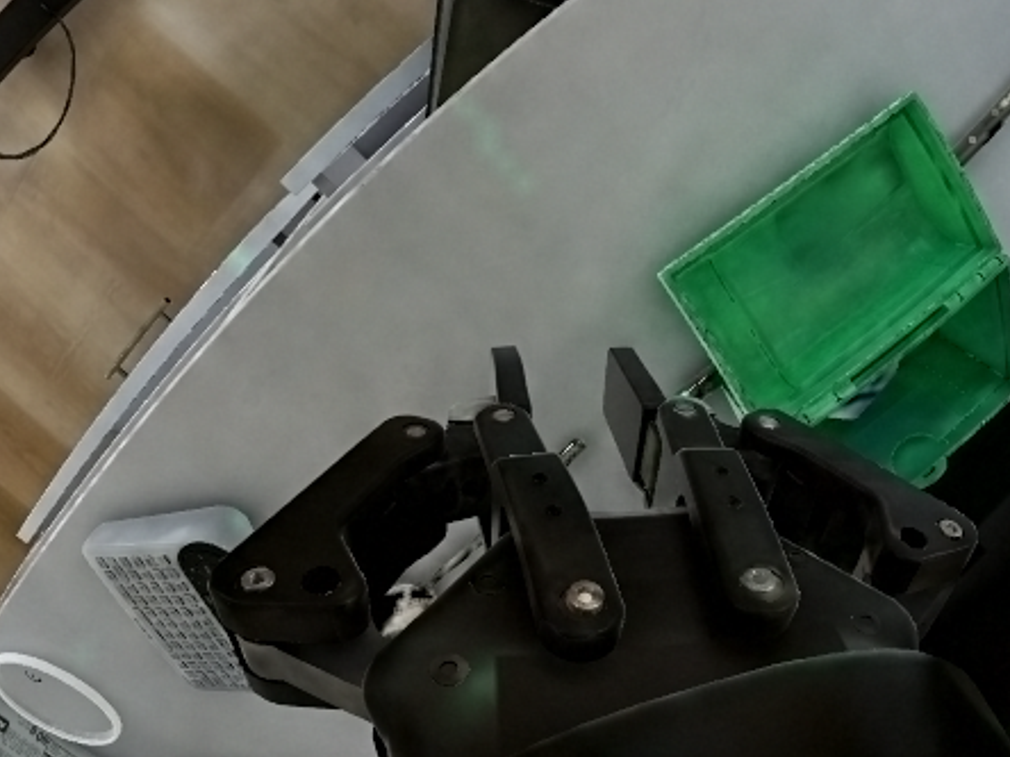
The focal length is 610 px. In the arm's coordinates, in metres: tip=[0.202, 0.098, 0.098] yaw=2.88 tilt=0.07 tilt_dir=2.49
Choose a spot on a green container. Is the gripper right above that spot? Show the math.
Green container: pixel (917, 242)
Going straight down, the gripper lands at: (520, 290)
Gap right in the image ≈ 0.183 m
Gap up in the image ≈ 0.031 m
Image right, in the arm's axes = (cos(yaw), sin(yaw)) = (cos(2.88), sin(2.88)) = (-0.966, 0.259)
Image up, in the arm's axes = (-sin(yaw), cos(yaw)) = (-0.259, -0.966)
Move = gap right * image right + gap up * image up = 0.183 * (-0.966, 0.259) + 0.031 * (-0.259, -0.966) = (-0.185, 0.017) m
Target = tip + move = (0.202, 0.098) + (-0.185, 0.017) = (0.017, 0.115) m
Length of the move = sqrt((-0.185)^2 + 0.017^2) = 0.186 m
Lined up (within 0.02 m)? 0.186 >= 0.02, so no
